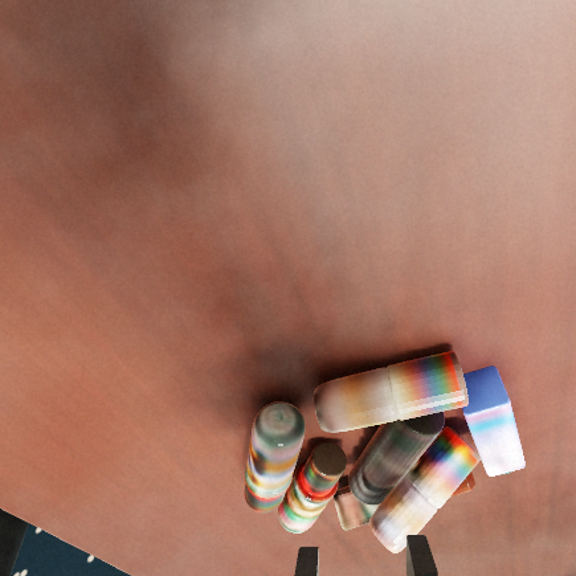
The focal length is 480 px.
Check whether the end effector's approach axis comes within 3 cm of the surface at [321, 466]. Yes or no? Answer: yes
If I'm the end effector, what's the offset to the multicolored cylinder at pixel [331, 460] from my fingertips? Reply in plain English. Answer: Your fingertips get to the multicolored cylinder at pixel [331, 460] if you move the hand 1.2 cm left, 1.1 cm up and 5.2 cm forward.
The surface at [360, 493] within 9 cm of the fingers' ends? Yes or no? Answer: yes
Fingertips to the surface at [12, 544], what's the distance? Reply in plain English. Answer: The Euclidean distance from the gripper fingertips to the surface at [12, 544] is 23.5 cm.
How far should the end effector advance along its axis to be level with the surface at [321, 466]? Reply in plain English. Answer: In the gripper's forward direction, the gap from the tips to the surface at [321, 466] measures 4.8 cm.
